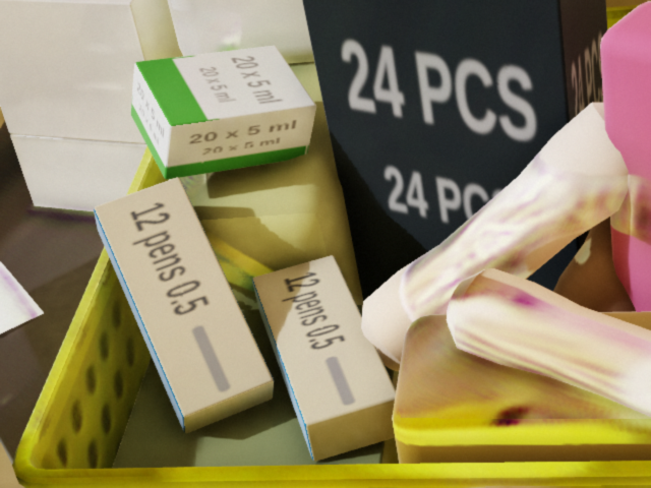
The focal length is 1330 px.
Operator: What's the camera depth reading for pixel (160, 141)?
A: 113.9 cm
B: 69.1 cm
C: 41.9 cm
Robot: C
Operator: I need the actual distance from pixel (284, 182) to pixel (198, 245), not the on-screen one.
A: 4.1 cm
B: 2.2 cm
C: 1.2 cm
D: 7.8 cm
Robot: A
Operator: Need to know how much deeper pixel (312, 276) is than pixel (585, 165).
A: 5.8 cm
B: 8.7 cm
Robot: A
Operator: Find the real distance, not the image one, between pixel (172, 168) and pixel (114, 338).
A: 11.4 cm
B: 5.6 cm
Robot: B
